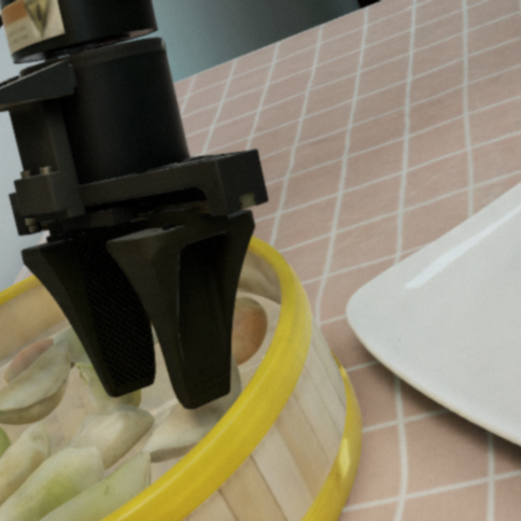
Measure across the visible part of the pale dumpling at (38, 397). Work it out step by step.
Real size ≈ 2.4 cm
Edges: (19, 375), (51, 413)
Size in the image = √((51 − 19)² + (413 − 375)²) = 50 px
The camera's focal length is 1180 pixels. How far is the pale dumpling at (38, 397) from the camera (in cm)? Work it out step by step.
Distance = focal length × real size ÷ size in the image = 1180 × 2.4 ÷ 50 = 56.6 cm
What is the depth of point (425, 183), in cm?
66.0
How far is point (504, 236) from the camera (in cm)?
55.4
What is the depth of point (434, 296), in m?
0.54
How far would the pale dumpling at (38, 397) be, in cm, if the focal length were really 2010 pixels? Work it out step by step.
Distance = focal length × real size ÷ size in the image = 2010 × 2.4 ÷ 50 = 96.5 cm
